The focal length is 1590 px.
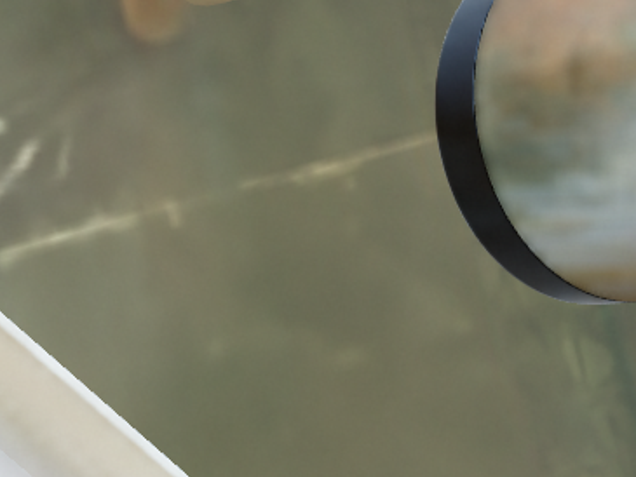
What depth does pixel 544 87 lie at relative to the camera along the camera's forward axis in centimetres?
40.7

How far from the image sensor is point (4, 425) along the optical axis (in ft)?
1.193

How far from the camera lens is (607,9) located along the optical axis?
1.286ft

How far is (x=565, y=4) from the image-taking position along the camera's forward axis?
407 millimetres

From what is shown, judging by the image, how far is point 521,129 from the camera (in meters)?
0.415

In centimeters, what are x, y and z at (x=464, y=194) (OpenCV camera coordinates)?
(4.0, -1.2, 44.1)

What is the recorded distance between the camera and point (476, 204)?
43.9 centimetres

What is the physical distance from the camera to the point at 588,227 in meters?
0.413

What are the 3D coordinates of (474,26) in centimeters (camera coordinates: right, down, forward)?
(4.3, -5.8, 43.7)

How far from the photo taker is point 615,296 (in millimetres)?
445

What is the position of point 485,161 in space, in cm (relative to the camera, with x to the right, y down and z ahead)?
(4.5, -2.1, 42.9)

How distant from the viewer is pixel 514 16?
423mm
